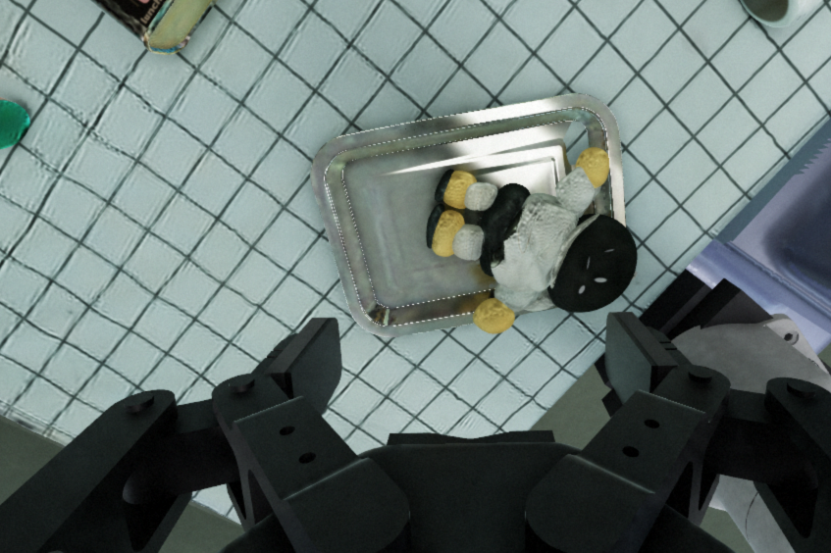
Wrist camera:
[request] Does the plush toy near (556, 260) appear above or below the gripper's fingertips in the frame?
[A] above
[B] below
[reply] A
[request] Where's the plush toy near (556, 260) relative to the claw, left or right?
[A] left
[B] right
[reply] B
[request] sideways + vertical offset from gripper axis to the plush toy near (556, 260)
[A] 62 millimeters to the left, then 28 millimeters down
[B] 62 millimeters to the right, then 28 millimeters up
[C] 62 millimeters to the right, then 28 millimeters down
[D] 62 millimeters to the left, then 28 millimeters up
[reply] C
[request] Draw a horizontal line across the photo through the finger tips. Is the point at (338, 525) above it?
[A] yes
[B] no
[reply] B
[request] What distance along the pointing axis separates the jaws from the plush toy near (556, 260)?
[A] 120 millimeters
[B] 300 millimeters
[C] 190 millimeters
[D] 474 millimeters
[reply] C
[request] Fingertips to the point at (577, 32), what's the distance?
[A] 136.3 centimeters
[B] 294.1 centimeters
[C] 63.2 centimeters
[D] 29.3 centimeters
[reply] D
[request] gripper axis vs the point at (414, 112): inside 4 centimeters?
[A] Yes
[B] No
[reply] B
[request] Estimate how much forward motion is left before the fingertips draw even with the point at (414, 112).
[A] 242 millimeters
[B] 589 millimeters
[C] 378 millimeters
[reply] A
